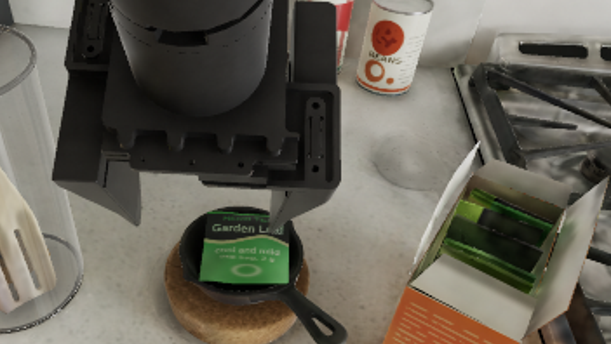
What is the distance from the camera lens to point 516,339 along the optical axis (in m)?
0.298

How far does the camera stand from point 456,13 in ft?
2.433

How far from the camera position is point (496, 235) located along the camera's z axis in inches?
14.45

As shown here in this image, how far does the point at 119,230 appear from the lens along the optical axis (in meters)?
0.458

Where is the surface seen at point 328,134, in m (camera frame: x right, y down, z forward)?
(0.008, -0.016, 0.233)

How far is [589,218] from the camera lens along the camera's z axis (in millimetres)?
343

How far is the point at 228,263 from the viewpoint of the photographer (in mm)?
373

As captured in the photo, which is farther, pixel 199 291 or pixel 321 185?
pixel 199 291

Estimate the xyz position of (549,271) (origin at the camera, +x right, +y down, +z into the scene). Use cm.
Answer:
(14.6, 6.3, 33.6)

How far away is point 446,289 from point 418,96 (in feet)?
1.454

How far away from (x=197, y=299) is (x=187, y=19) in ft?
0.880

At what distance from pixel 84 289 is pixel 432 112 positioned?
1.554 ft

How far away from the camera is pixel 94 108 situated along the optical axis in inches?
8.98

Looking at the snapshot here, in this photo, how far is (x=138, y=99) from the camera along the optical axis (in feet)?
0.678

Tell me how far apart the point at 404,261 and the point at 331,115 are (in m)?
0.273
